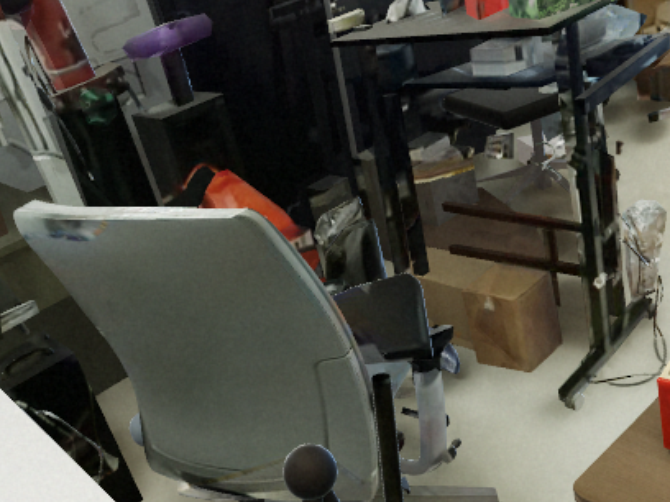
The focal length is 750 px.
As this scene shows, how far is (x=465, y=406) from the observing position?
197.1 cm

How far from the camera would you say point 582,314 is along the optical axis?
7.290ft

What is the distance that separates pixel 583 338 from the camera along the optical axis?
2.111 m

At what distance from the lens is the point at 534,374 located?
2019mm

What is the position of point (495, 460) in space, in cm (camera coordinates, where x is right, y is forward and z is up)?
(38.2, 176.7, -49.9)

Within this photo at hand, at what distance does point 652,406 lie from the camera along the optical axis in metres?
0.810

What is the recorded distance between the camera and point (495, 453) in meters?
1.787

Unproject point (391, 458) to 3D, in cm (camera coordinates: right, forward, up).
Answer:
(3.9, 51.1, -14.3)

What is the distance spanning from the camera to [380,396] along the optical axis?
0.501 m

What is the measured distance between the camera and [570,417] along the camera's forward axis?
1836mm

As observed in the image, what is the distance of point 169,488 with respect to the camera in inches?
77.21

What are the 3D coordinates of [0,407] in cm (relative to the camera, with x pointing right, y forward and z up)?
(-48.8, 110.2, -23.0)
